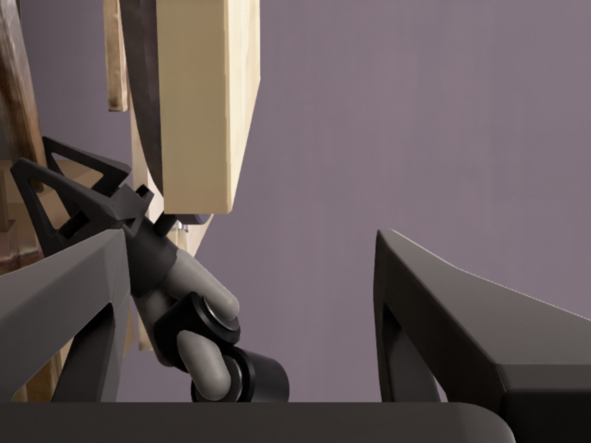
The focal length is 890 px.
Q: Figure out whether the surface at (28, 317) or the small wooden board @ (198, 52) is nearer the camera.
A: The surface at (28, 317) is nearer.
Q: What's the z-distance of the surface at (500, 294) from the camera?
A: It's 4.2 inches away.
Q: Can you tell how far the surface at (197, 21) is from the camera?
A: 8.6 inches.
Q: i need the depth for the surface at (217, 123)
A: The surface at (217, 123) sits about 8.8 inches away.
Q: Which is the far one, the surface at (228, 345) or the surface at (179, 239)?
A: I'd go with the surface at (179, 239).
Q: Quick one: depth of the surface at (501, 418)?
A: 3.0 inches or so.
